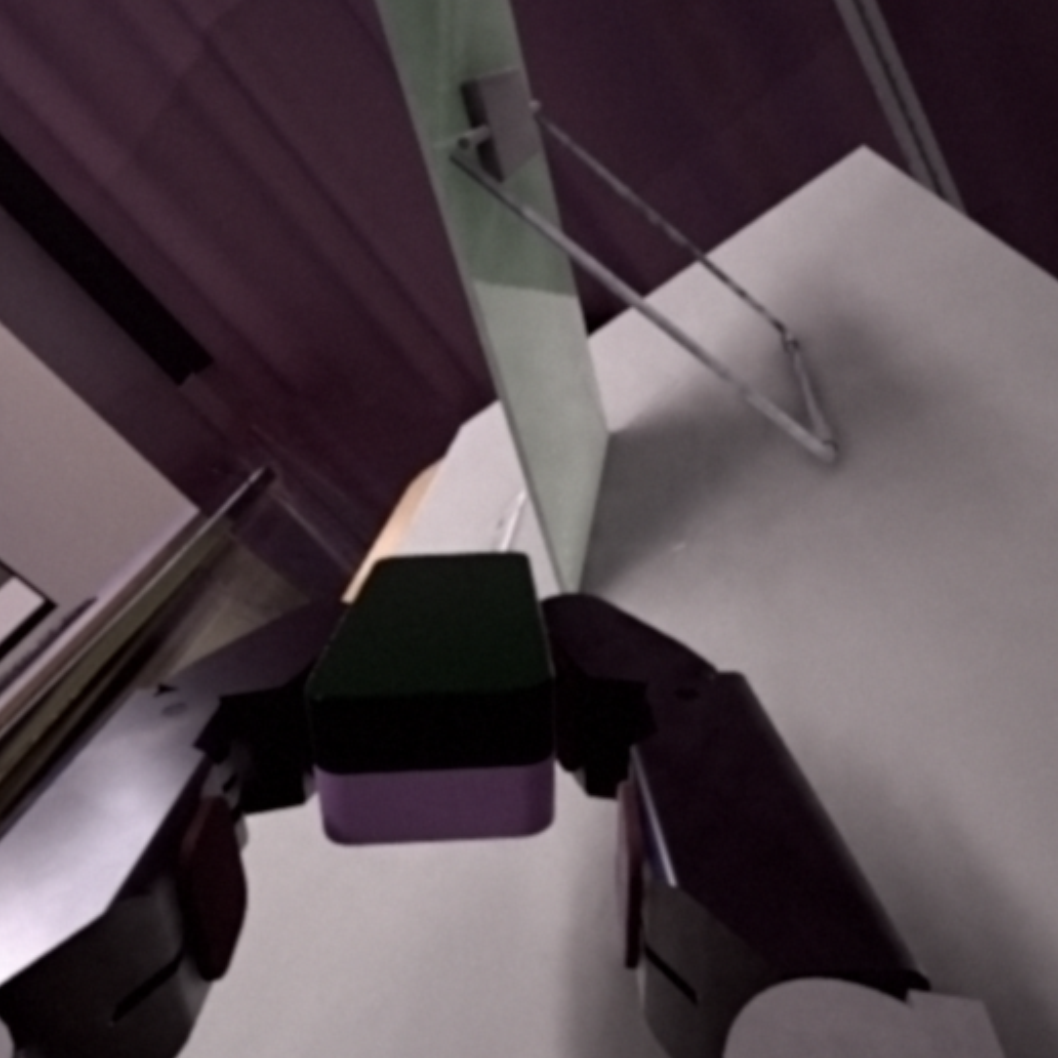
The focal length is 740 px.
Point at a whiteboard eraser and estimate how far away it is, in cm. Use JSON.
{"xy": [470, 653], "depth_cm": 15.6}
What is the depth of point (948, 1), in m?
1.233
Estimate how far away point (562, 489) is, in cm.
39.9
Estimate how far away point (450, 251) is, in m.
1.595
